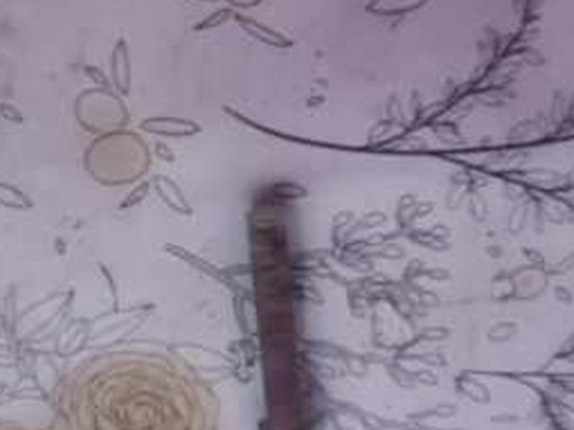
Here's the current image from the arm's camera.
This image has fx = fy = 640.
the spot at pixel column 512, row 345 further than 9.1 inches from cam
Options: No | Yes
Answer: No
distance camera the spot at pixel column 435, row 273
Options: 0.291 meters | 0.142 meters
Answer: 0.142 meters
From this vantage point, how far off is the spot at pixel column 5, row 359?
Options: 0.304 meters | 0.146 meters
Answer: 0.146 meters
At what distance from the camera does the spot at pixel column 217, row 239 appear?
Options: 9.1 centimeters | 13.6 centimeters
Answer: 13.6 centimeters
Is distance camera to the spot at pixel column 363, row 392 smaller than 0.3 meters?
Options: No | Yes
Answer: Yes
